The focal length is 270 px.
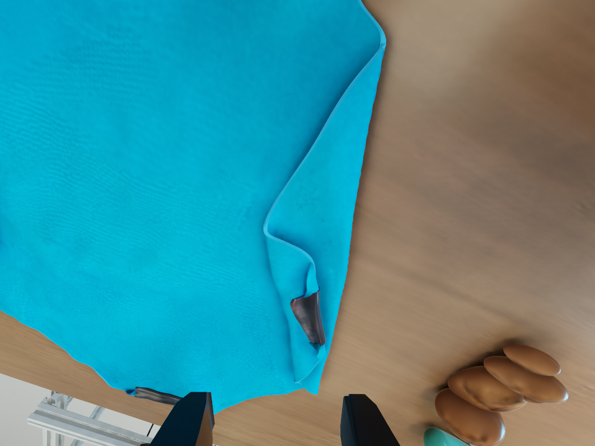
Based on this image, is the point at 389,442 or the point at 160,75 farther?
the point at 160,75

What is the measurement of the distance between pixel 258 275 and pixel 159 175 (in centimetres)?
7.6

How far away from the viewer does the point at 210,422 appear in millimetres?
104

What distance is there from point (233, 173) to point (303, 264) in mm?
59

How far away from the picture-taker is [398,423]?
0.231 m

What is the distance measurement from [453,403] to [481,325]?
0.065m

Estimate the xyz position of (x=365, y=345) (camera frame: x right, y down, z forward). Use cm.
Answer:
(4.7, 8.7, 18.6)

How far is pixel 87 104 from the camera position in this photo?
0.385 feet

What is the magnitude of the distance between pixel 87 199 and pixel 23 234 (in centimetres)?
5.7

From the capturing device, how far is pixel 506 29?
10.1cm

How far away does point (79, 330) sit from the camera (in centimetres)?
19.6

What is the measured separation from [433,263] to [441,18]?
0.110 metres

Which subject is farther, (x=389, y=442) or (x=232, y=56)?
(x=232, y=56)

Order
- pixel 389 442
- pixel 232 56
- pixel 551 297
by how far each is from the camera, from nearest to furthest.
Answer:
1. pixel 389 442
2. pixel 232 56
3. pixel 551 297

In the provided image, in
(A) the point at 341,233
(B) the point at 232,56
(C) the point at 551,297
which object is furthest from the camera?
(C) the point at 551,297

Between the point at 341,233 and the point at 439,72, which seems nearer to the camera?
the point at 439,72

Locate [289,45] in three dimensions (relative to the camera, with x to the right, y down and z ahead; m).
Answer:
(-0.004, -0.067, 0.104)

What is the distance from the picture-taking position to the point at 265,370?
0.656 ft

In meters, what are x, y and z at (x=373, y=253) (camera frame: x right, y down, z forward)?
(0.042, 0.018, 0.149)

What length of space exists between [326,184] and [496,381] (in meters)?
0.171

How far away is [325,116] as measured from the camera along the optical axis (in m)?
0.115

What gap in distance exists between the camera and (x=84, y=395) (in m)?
0.249

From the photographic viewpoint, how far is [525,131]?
11.7cm
